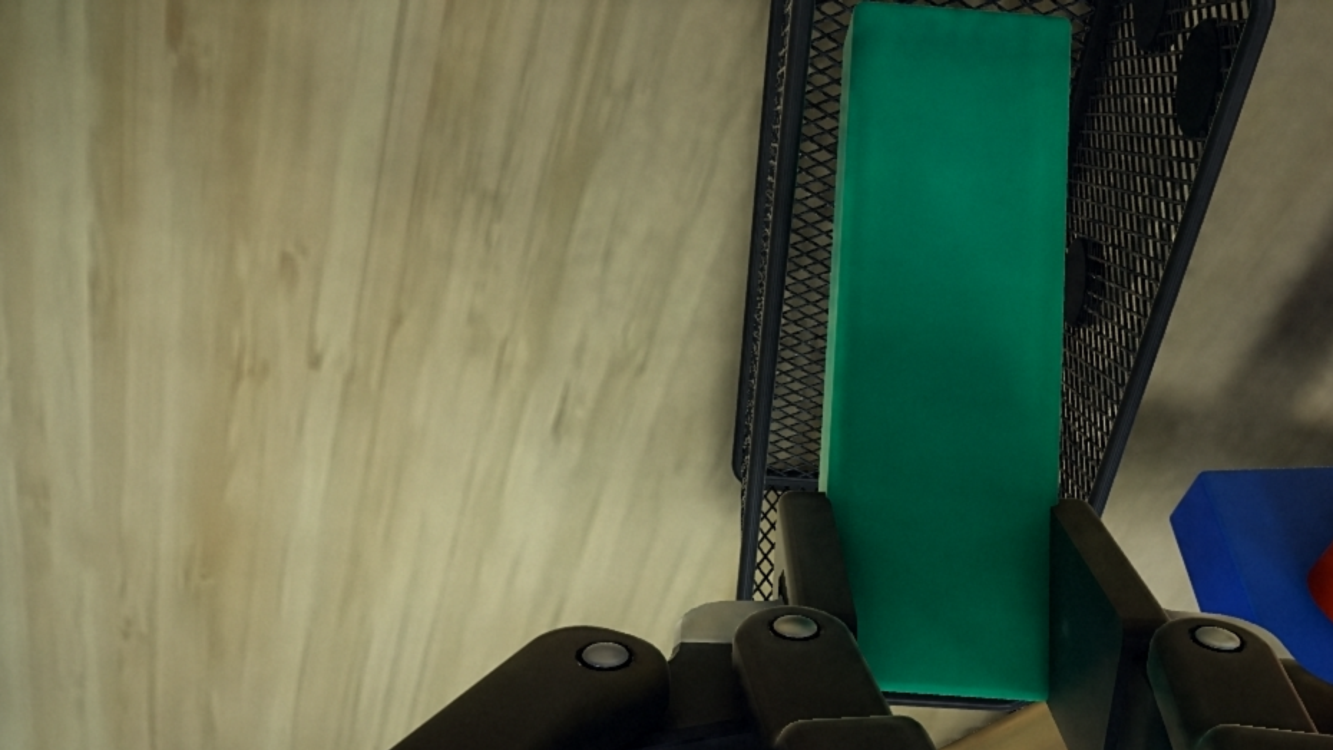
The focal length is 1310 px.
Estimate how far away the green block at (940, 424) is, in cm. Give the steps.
Physical size ≈ 9.0 cm
Endpoints: (928, 693), (961, 8)
Size in the image = √((961 - 928)² + (693 - 8)²) = 686 px
Depth = focal length × physical size / size in the image = 1310 × 9.0 / 686 = 17.2 cm
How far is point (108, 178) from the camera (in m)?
0.249
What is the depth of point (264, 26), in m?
0.229
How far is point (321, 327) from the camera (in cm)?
27.2
